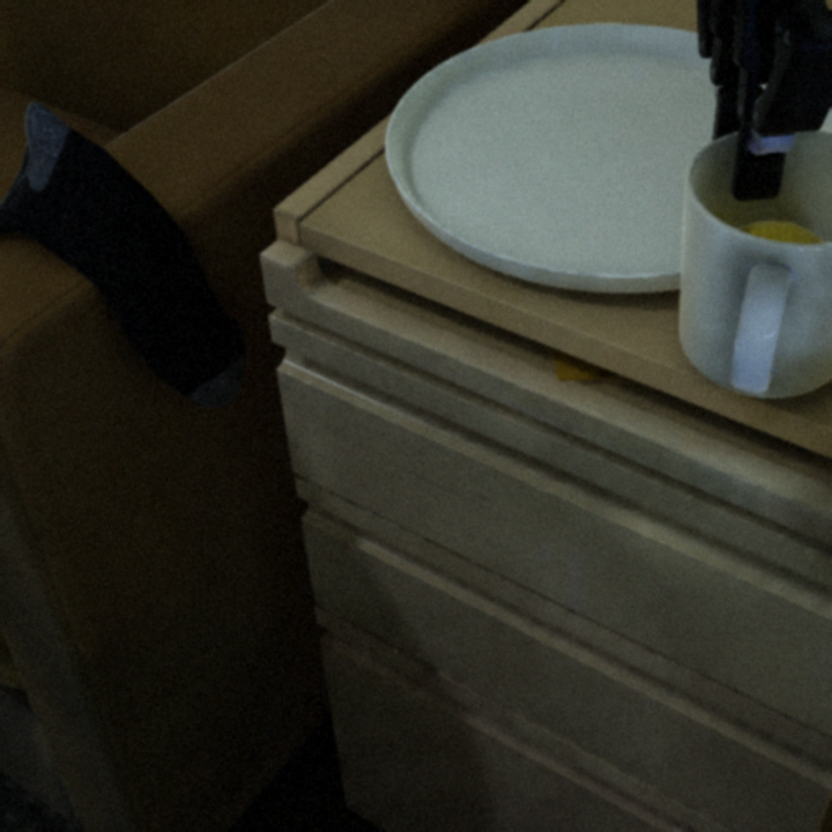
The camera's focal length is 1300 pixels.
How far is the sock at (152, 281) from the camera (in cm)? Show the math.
Real span ≈ 18.3 cm
Endpoints: (22, 164), (245, 366)
Apparent span = sqrt((245 - 22)^2 + (366 - 164)^2) = 301 px
Depth = focal length * real span / apparent span = 1300 * 18.3 / 301 = 79.0 cm
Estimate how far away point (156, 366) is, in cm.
78.9
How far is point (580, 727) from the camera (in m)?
0.86
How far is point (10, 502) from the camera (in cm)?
79.2
